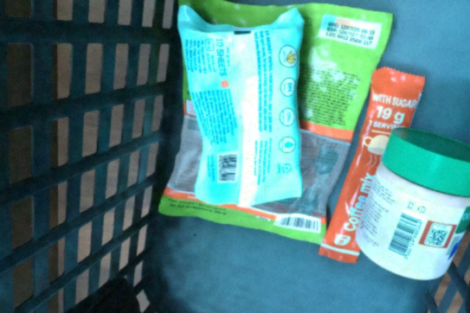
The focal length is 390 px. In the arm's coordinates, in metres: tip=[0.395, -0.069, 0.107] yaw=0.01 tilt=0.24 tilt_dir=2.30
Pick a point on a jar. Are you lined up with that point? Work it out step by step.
Jar: at (399, 234)
Spot straight below the gripper: (330, 128)
Gap right in the image ≈ 0.046 m
Gap up in the image ≈ -0.054 m
Image right, in the arm's axes = (cos(yaw), sin(yaw)) = (cos(0.01), sin(0.01)) = (1.000, 0.010)
Image up, in the arm's axes = (-sin(yaw), cos(yaw)) = (-0.010, 1.000)
Move = gap right · image right + gap up · image up = 0.046 · (1.000, 0.010) + (-0.054) · (-0.010, 1.000) = (0.047, -0.054) m
New position = tip + move = (0.395, -0.069) + (0.047, -0.054) = (0.442, -0.123) m
Distance to move = √(0.047² + (-0.054)²) = 0.072 m
Lined up (within 0.02 m)? 0.072 ≥ 0.02, so no
